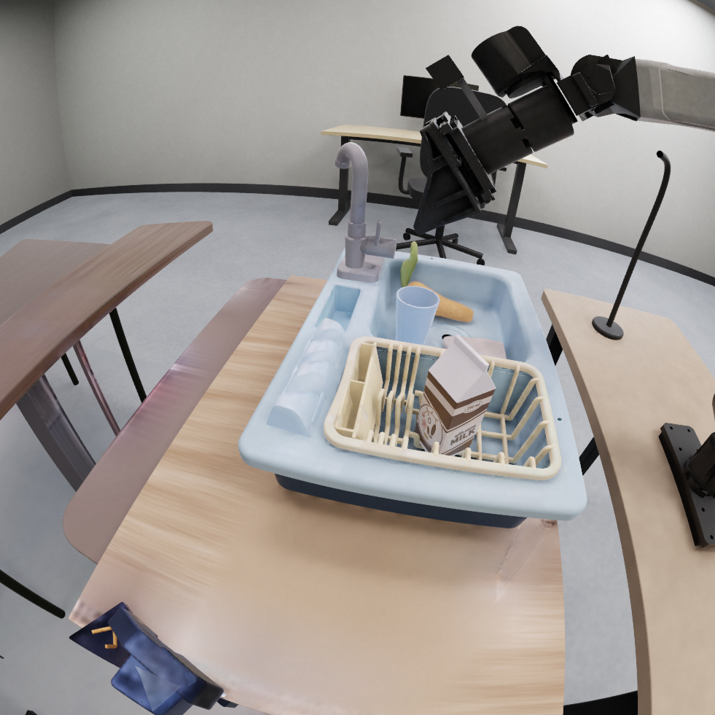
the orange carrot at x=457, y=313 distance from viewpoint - 50.0 centimeters.
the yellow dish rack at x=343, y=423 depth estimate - 30.8 centimeters.
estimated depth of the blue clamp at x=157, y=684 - 13.5 centimeters.
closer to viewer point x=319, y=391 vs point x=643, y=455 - Point x=319, y=391.
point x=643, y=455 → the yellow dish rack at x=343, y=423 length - 41.7 centimeters.
